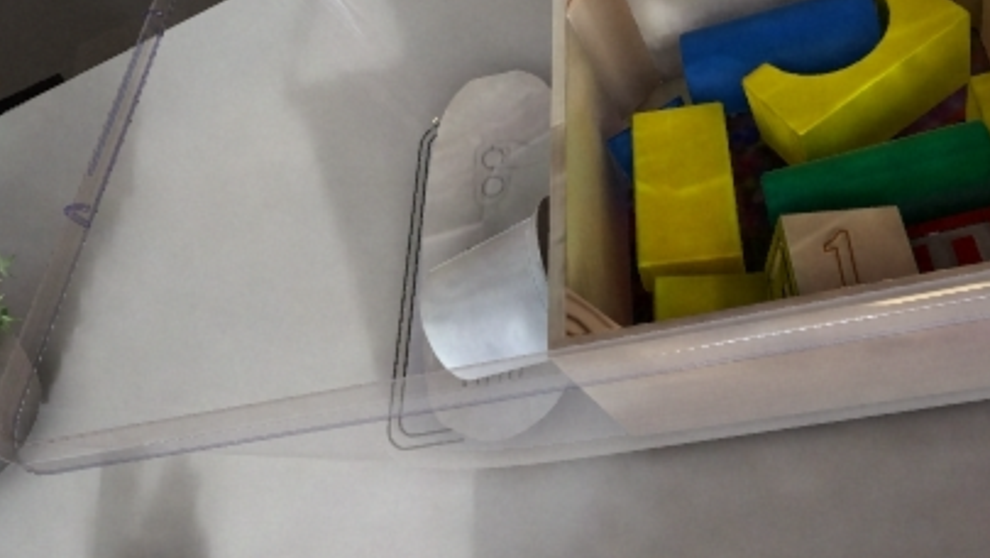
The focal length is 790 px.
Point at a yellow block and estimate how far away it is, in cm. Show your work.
Location: (700, 236)
Edges: (635, 202), (733, 189)
Size in the image = sqrt((733 - 635)**2 + (202 - 189)**2) = 99 px
Physical size ~ 2.9 cm
Depth = focal length * physical size / size in the image = 790 * 2.9 / 99 = 23.1 cm
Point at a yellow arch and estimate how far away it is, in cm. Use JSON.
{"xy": [861, 106], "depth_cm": 22.8}
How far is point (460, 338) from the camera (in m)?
0.227
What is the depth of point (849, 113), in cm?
22.8
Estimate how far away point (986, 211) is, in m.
0.202
